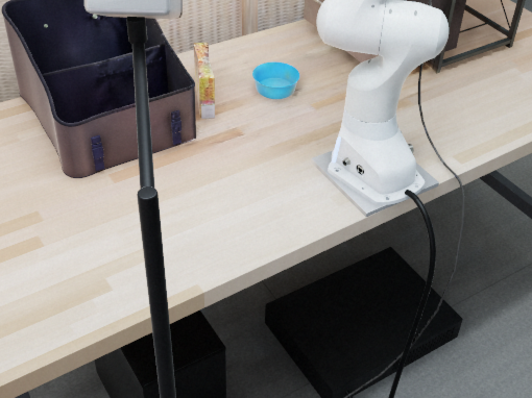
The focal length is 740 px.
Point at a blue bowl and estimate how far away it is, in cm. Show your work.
Location: (276, 85)
Edge pixels: (254, 80), (298, 80)
Size in pixels = 298 - 254 = 44 px
Physical size: about 11.0 cm
Depth = focal length * physical size / size in pixels = 740 * 11.0 / 44 = 185.0 cm
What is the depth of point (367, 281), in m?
2.321
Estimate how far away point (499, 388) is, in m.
2.163
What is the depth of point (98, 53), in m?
1.834
